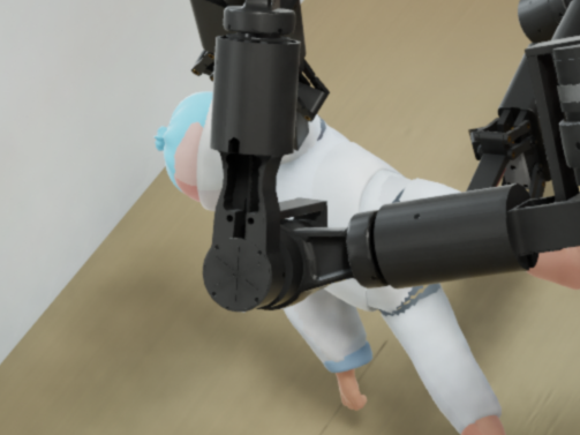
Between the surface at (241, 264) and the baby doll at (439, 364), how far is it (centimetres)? 40
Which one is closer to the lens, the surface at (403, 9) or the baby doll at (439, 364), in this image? baby doll at (439, 364)
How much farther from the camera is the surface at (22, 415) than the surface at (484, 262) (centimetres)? 70
